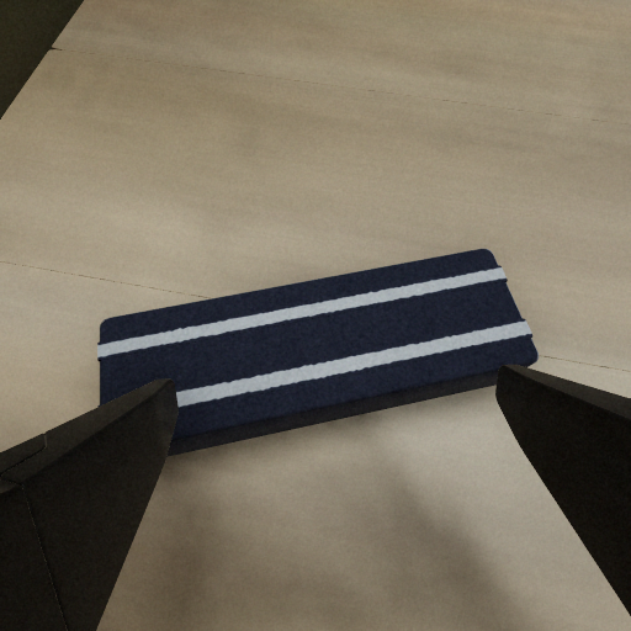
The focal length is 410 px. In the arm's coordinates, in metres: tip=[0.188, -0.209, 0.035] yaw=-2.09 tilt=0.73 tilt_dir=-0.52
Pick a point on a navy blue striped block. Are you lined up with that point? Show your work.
Navy blue striped block: pixel (324, 339)
Where the gripper would land, going straight down: (329, 427)
Offset right in the image ≈ -0.001 m
Offset up in the image ≈ 0.027 m
Image right, in the arm's axes = (cos(yaw), sin(yaw)) = (cos(-2.09), sin(-2.09)) = (-0.496, -0.868)
Image up, in the arm's axes = (-sin(yaw), cos(yaw)) = (0.868, -0.496)
Move = offset right · image right + offset up · image up = -0.001 · (-0.496, -0.868) + 0.027 · (0.868, -0.496) = (0.024, -0.013) m
Goal = tip + move = (0.188, -0.209) + (0.024, -0.013) = (0.212, -0.222) m
Distance to move = √(0.024² + (-0.013)²) = 0.027 m
Lined up (within 0.02 m)? 0.027 ≥ 0.02, so no
